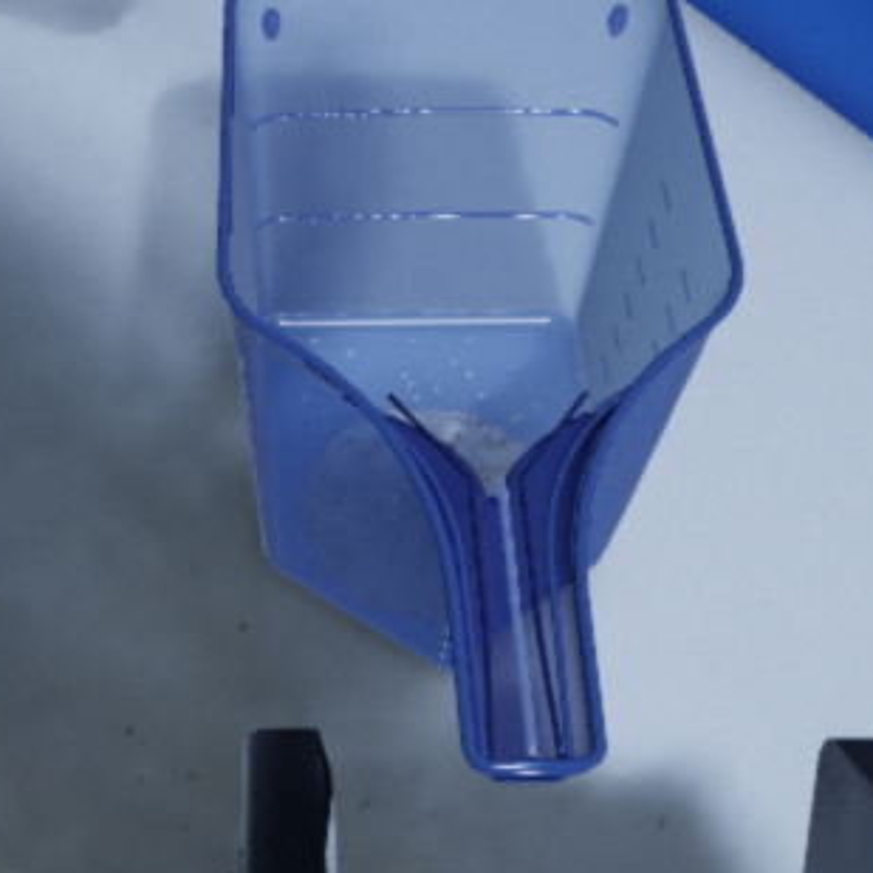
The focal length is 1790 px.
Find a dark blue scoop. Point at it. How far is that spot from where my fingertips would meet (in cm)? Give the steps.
Where the fingertips would meet: pixel (562, 806), depth ≈ 17.1 cm
Dark blue scoop: pixel (365, 151), depth ≈ 27.8 cm
Ahead = object depth − fingertip depth = 27.8 − 17.1 = 10.7 cm
Right of the fingertips ≈ -1.1 cm
Down from the fingertips ≈ -8.8 cm
Total distance = √(ahead² + right² + down²) = √(10.7² + (-1.1)² + (-8.8)²) = 13.9 cm
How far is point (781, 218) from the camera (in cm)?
31.6
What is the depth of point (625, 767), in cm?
26.0
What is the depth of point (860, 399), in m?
0.295
